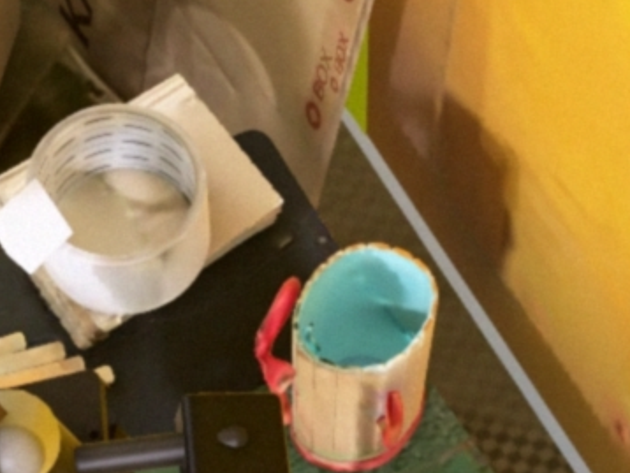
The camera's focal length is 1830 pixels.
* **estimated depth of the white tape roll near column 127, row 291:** 97.7 centimeters
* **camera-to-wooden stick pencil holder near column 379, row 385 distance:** 88.9 centimeters
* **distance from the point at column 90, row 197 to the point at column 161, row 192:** 4.0 centimeters
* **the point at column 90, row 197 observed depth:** 103.7 centimeters
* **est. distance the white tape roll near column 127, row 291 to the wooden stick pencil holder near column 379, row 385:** 16.3 centimeters
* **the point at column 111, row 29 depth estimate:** 133.6 centimeters
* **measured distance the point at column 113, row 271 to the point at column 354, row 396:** 15.0 centimeters
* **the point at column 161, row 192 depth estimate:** 103.8 centimeters
